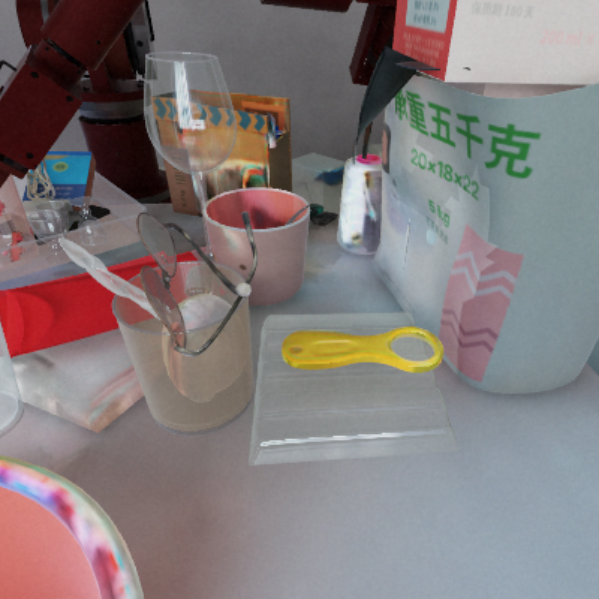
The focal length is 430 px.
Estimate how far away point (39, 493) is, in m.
0.13
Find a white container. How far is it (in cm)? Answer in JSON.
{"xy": [560, 178], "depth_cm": 25.2}
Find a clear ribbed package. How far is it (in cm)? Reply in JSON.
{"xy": [309, 414], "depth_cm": 29.6}
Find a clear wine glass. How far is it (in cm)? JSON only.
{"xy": [190, 86], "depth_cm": 35.5}
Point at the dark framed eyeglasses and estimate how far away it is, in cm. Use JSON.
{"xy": [160, 241], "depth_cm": 30.2}
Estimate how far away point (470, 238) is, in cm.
31.0
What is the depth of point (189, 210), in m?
0.57
